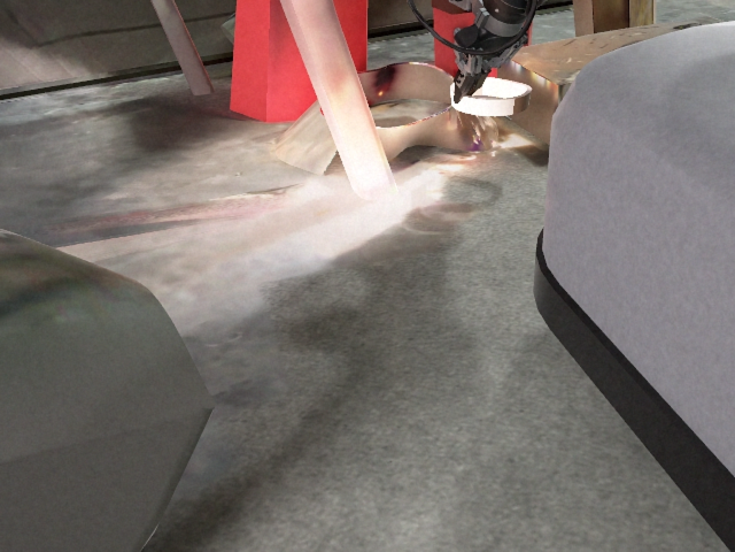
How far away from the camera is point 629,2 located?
1.45 meters

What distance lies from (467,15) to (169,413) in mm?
960

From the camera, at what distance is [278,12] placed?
1240 millimetres

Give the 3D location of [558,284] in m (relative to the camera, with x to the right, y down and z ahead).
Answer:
(0.155, 0.007, 0.676)

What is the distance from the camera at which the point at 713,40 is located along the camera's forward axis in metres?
0.66

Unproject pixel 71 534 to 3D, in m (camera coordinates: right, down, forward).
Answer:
(-0.174, 0.152, 0.490)

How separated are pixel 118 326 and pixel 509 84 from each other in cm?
67.9

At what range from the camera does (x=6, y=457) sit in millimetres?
465

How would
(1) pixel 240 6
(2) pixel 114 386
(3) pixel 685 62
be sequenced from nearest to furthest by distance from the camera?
1. (2) pixel 114 386
2. (3) pixel 685 62
3. (1) pixel 240 6

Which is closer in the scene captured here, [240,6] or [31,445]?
[31,445]

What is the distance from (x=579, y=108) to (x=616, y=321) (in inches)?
6.26

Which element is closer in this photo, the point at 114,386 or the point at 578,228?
the point at 114,386

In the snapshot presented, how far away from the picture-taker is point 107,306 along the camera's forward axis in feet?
1.94

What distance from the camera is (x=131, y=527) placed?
51.4 cm

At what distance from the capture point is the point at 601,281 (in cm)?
60.0

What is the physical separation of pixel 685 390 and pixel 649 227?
0.10 meters

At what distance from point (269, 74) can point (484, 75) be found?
40.5 centimetres

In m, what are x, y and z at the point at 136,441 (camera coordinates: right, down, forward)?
(-0.142, 0.101, 0.509)

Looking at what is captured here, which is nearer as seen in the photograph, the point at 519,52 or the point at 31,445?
the point at 31,445

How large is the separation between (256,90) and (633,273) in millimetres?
887

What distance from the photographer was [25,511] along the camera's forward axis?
47.1 centimetres

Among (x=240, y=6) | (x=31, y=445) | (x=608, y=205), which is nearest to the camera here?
(x=31, y=445)

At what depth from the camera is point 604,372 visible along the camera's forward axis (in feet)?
2.00
